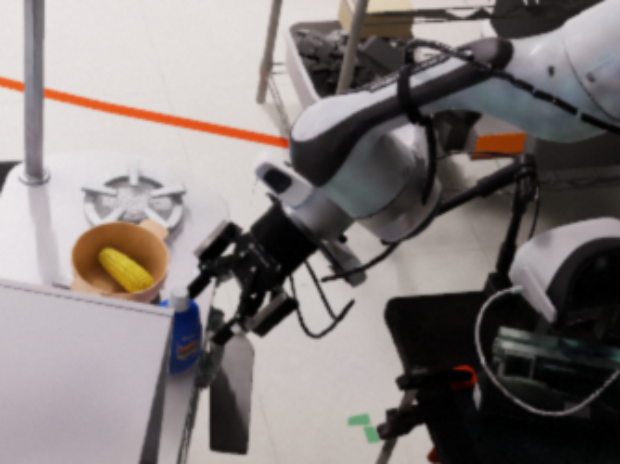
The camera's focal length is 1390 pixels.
what is distance of the point at (273, 132) to the camera
I need it in meters. 3.32
More than 8 meters between the camera and the point at (271, 17)? Nope
In the actual world, the point at (567, 208) is how far from the point at (364, 119) (meters)? 1.96
Please report the distance between the lens and the point at (2, 451). I need it in meters. 1.09
Is the point at (364, 119) or is the point at (359, 8) the farther one from the camera? point at (359, 8)
Roughly how far is the point at (359, 8) from the point at (607, 140) in the actual scene (meters)? 0.79
